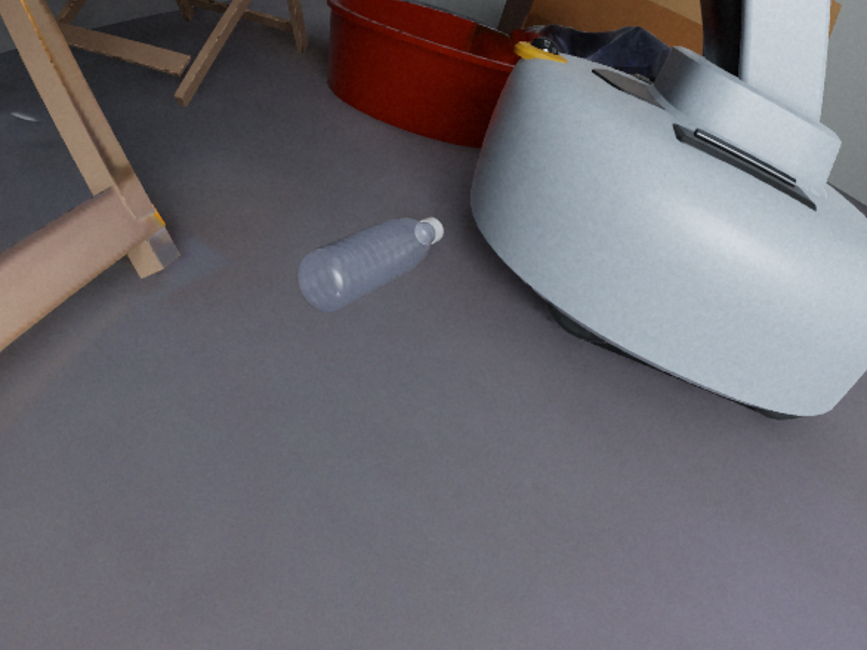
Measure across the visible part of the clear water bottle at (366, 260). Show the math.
True size ≈ 6.2 cm
Opposite edges: (353, 233), (381, 288)
Size in pixels = sqrt((381 - 353)^2 + (288 - 233)^2) = 62 px
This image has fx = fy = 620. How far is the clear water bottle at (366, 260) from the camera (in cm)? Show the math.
Depth = focal length * true size / size in pixels = 620 * 6.2 / 62 = 62.0 cm
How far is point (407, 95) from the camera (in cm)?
106.9
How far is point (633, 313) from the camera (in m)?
0.551
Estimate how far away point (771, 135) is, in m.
0.550
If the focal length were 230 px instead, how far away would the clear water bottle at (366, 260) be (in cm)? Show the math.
Depth = focal length * true size / size in pixels = 230 * 6.2 / 62 = 23.0 cm
